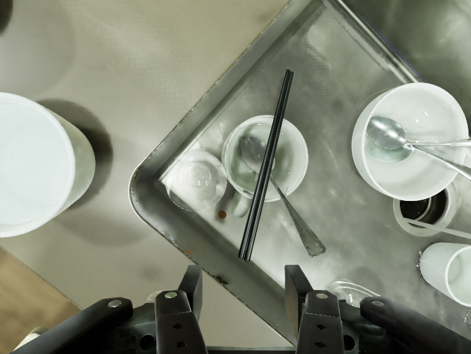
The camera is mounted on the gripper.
Need the left-right offset of the white bowl at [395, 116] wrt the fingertips. Roughly is fine.
right 0.22 m
does the chopstick at [246, 258] fall within 0.1 m of gripper tips
(Y/N)
N
how far forward must the claw go to be level with the white bowl at [395, 116]
Roughly is fine.
0.29 m
To line the hand up with the small glass at [192, 189], how far left or right, and how far up or down? Roughly is fine.
left 0.07 m and up 0.02 m
What's the left-right and up-down distance between where the gripper is pointing and the surface at [82, 129]? Roughly is fine.
left 0.13 m and up 0.09 m
how far the spoon at [465, 170] from gripper fingers
Roughly is fine.
0.43 m
